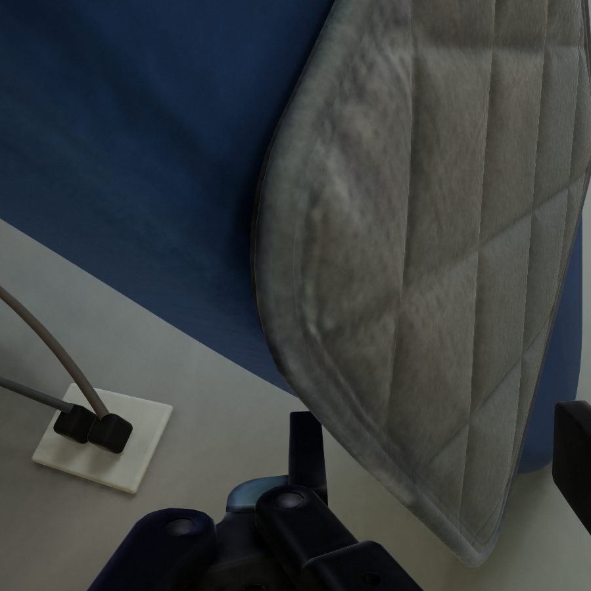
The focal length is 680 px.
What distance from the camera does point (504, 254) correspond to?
20.9 centimetres

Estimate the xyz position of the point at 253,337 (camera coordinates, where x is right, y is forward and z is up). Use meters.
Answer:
(-0.010, 0.156, -0.010)

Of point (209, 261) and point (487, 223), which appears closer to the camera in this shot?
point (209, 261)

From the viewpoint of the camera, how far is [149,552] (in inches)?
4.19

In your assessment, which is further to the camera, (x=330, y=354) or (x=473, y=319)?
(x=473, y=319)

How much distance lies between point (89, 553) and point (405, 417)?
418 mm

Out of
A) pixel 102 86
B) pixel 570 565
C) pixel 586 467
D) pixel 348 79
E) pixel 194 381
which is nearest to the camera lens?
pixel 102 86

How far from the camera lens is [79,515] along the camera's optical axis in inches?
20.72

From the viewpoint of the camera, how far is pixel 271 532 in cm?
11.1

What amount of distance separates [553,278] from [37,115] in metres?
0.227

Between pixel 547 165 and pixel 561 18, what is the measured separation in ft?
0.159

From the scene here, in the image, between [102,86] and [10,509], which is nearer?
[102,86]

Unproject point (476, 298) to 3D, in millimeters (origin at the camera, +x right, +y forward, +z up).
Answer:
(52, 196, -1)

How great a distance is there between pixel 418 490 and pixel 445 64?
0.106 m

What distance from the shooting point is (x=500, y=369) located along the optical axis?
0.223 m

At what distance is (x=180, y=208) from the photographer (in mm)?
112

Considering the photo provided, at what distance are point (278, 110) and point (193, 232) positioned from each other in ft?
0.090

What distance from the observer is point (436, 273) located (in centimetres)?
16.4

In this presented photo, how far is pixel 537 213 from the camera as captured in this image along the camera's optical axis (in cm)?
24.0

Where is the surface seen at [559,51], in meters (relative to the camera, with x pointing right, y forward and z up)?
(0.091, 0.234, 0.084)

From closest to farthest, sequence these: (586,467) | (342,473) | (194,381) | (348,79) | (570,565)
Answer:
(348,79) → (586,467) → (570,565) → (342,473) → (194,381)

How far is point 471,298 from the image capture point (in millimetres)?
187
